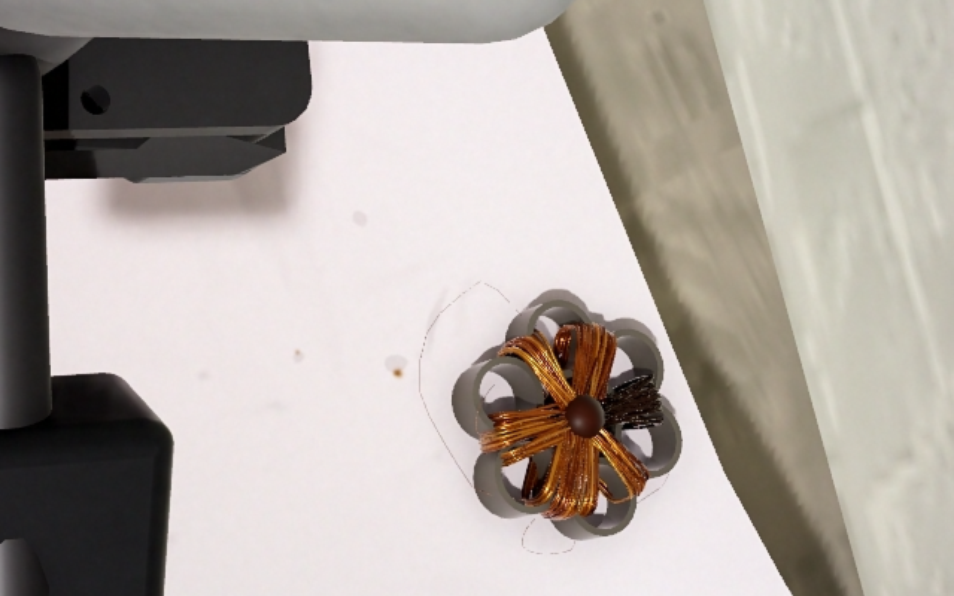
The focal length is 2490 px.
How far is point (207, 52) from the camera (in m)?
0.335
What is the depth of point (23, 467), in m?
0.297
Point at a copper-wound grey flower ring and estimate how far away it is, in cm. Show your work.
Position in the image: (585, 417)
Opposite edges: (536, 306), (599, 537)
Size in the image = sqrt((599 - 536)**2 + (537 - 306)**2) = 239 px
Physical size ~ 6.5 cm
Distance from the camera = focal length * physical size / size in the image = 2490 * 6.5 / 239 = 67.7 cm
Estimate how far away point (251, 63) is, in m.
0.337
